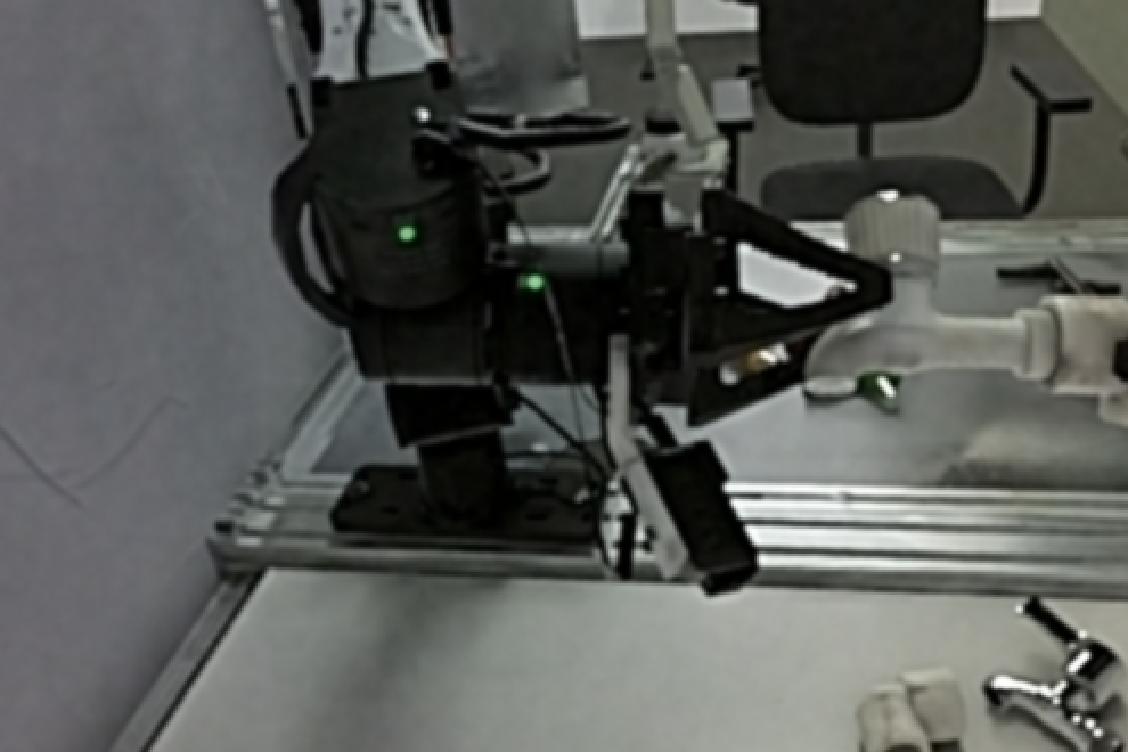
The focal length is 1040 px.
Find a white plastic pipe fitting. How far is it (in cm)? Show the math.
Position in the image: (894, 714)
Endpoints: (862, 738), (963, 704)
Size in pixels = √((963 − 862)² + (738 − 704)²) = 107 px
True size ≈ 5.9 cm
Depth = focal length × true size / size in pixels = 1040 × 5.9 / 107 = 57.3 cm
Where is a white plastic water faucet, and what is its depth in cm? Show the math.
Position in the image: (914, 242)
Endpoints: (918, 196), (932, 366)
Size in pixels = √((932 − 918)² + (366 − 196)²) = 171 px
True size ≈ 7.0 cm
Depth = focal length × true size / size in pixels = 1040 × 7.0 / 171 = 42.6 cm
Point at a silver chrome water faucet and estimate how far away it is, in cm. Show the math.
Position in the image: (1065, 705)
Endpoints: (1046, 723), (1094, 640)
Size in pixels = √((1094 − 1046)² + (723 − 640)²) = 96 px
True size ≈ 5.8 cm
Depth = focal length × true size / size in pixels = 1040 × 5.8 / 96 = 62.8 cm
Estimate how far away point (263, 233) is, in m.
0.856
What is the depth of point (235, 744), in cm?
63.1
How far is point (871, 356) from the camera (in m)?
0.406
